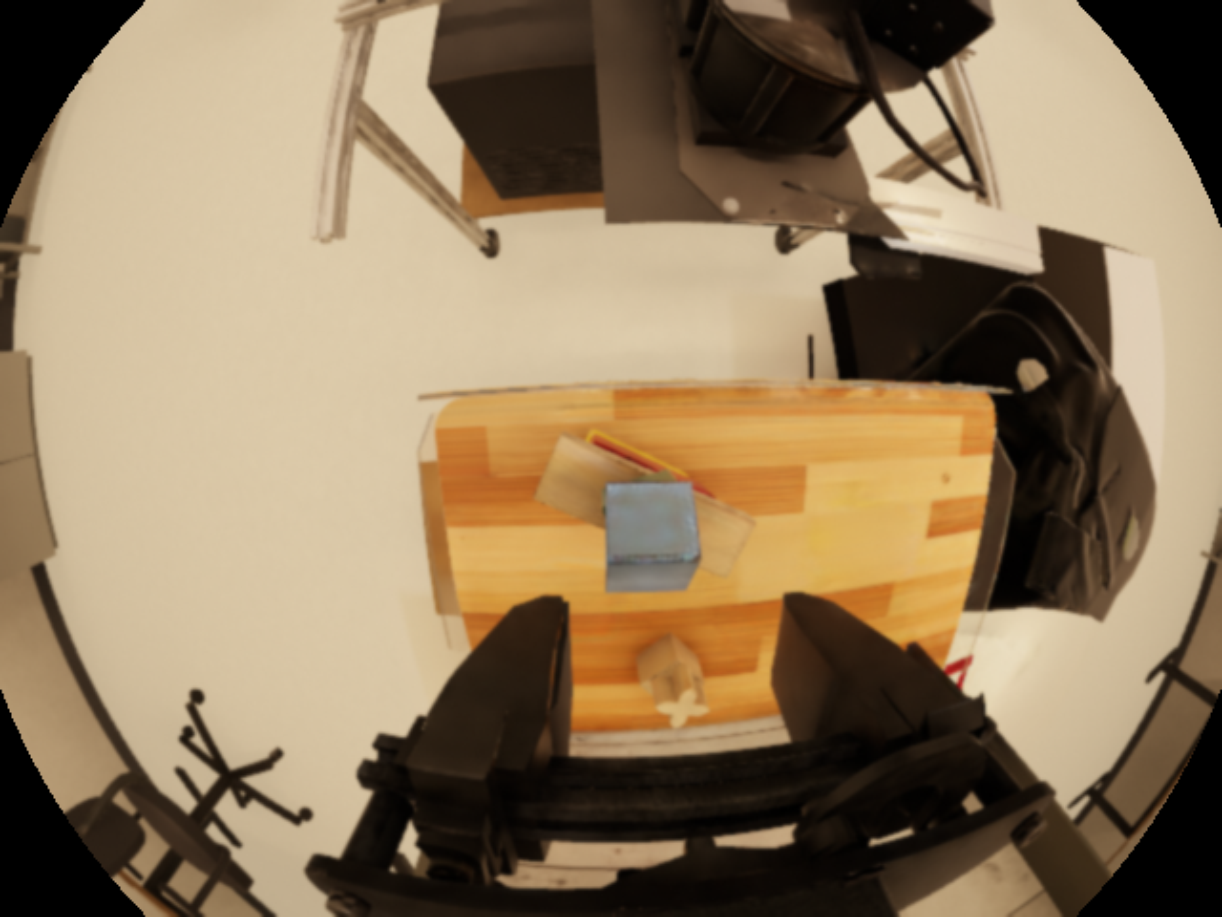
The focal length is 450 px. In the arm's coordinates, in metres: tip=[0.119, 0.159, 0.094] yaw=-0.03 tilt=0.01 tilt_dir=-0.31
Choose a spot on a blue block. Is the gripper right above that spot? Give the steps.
Blue block: pixel (661, 539)
Spot straight below the gripper: (655, 560)
Offset right in the image: about 0.002 m
Offset up in the image: about 0.005 m
Image right, in the arm's axes = (cos(yaw), sin(yaw)) = (cos(-0.03), sin(-0.03)) = (1.000, -0.030)
Image up, in the arm's axes = (-sin(yaw), cos(yaw)) = (0.030, 1.000)
Move = offset right * image right + offset up * image up = 0.002 * (1.000, -0.030) + 0.005 * (0.030, 1.000) = (0.002, 0.005) m
Target = tip + move = (0.119, 0.159) + (0.002, 0.005) = (0.121, 0.164) m
Length of the move = sqrt(0.002^2 + 0.005^2) = 0.005 m
Lined up (within 0.02 m)? 0.005 < 0.02, so yes
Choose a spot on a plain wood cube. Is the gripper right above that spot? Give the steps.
Plain wood cube: pixel (655, 661)
Spot straight below the gripper: (655, 560)
Offset right in the image: about 0.016 m
Offset up in the image: about -0.118 m
Image right, in the arm's axes = (cos(yaw), sin(yaw)) = (cos(-0.03), sin(-0.03)) = (1.000, -0.030)
Image up, in the arm's axes = (-sin(yaw), cos(yaw)) = (0.030, 1.000)
Move = offset right * image right + offset up * image up = 0.016 * (1.000, -0.030) + (-0.118) * (0.030, 1.000) = (0.012, -0.118) m
Target = tip + move = (0.119, 0.159) + (0.012, -0.118) = (0.131, 0.041) m
Length of the move = sqrt(0.012^2 + (-0.118)^2) = 0.119 m
Lined up (within 0.02 m)? 0.119 >= 0.02, so no
